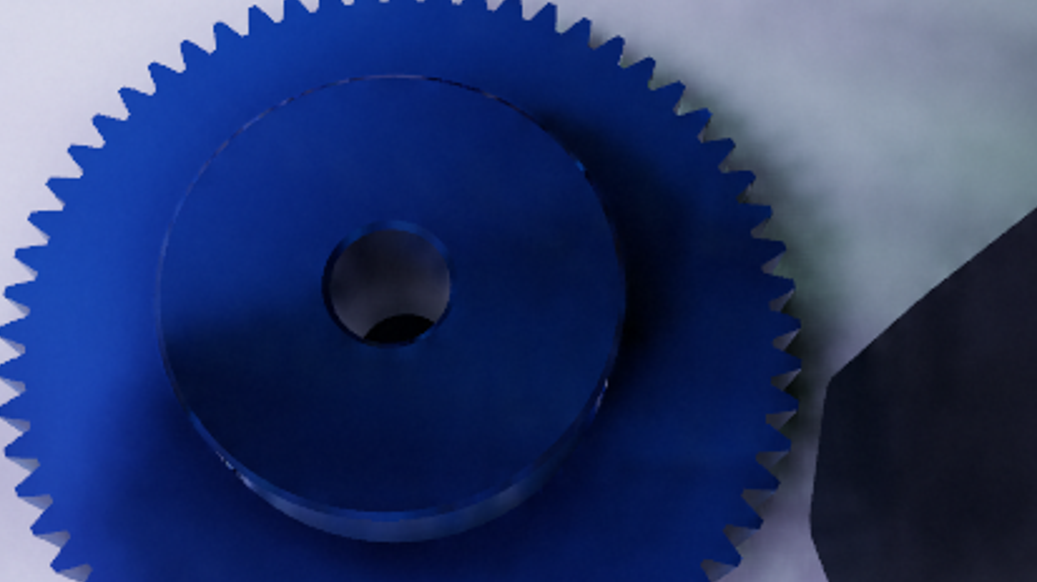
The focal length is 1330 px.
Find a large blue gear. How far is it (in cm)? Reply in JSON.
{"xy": [244, 405], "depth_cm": 9.1}
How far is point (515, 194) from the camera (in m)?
0.095
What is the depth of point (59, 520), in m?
0.099
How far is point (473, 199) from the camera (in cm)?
9.5
